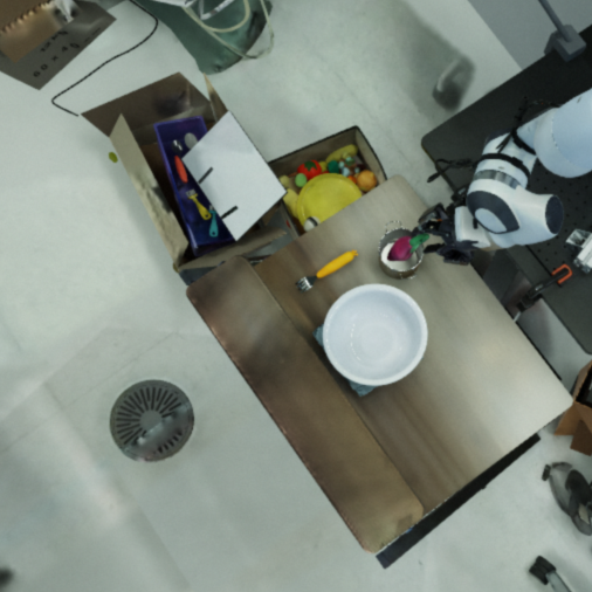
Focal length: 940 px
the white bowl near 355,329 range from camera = 1.95m
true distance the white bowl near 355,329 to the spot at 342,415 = 0.22m
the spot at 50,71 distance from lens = 2.94m
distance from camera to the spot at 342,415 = 1.79m
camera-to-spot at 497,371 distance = 1.93m
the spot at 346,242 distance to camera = 2.02m
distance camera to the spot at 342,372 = 1.85m
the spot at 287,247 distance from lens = 2.02m
